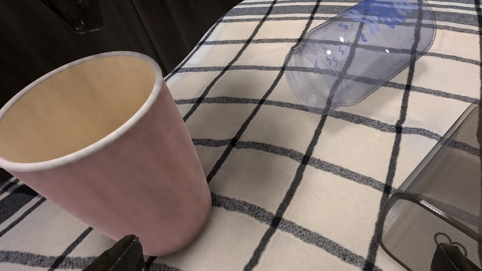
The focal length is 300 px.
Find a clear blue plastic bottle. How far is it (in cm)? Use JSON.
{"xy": [313, 76], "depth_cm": 27.3}
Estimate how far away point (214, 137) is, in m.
0.25
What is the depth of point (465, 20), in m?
0.32
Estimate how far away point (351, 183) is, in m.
0.21
